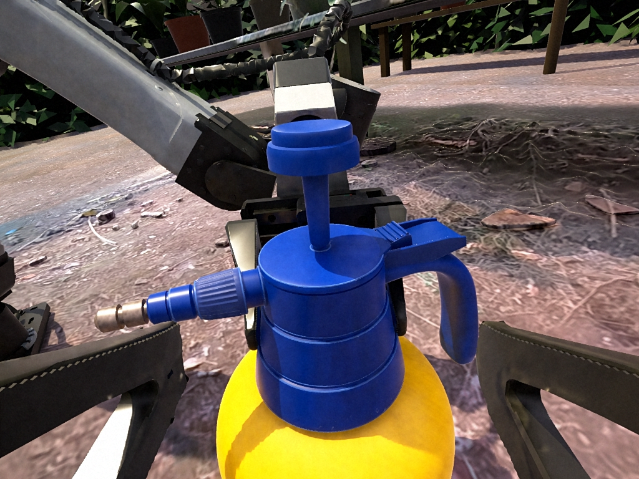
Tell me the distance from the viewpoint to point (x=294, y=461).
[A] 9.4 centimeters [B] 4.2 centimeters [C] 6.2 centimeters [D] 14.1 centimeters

[D]

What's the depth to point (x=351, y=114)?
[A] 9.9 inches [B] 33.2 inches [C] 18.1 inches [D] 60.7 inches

[A]

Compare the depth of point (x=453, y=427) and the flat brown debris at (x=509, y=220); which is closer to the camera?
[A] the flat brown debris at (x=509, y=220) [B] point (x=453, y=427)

[B]

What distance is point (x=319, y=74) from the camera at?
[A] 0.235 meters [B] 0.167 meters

[B]

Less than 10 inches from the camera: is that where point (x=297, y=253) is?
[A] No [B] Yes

[B]

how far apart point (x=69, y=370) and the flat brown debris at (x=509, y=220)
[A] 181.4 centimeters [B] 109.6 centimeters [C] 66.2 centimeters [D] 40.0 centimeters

[C]

